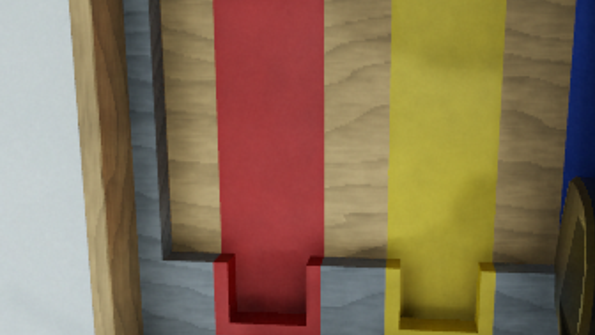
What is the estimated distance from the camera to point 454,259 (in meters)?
0.124

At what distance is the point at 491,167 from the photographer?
4.66 inches

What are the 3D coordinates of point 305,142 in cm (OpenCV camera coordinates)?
(0.2, -0.5, 12.5)

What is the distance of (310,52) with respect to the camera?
0.121m

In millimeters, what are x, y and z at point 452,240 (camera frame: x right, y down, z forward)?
(33, 15, 123)

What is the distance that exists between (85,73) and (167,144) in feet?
0.080

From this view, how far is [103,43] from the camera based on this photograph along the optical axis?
0.114m

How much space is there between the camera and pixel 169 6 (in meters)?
0.124

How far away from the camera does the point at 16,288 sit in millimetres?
237

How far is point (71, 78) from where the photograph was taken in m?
0.215

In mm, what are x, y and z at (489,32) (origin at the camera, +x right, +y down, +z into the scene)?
(38, -27, 113)

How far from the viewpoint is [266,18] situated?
4.76 inches

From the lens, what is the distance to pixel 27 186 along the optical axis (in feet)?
0.745

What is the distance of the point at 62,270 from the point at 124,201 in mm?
122

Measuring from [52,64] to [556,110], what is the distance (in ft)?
0.558
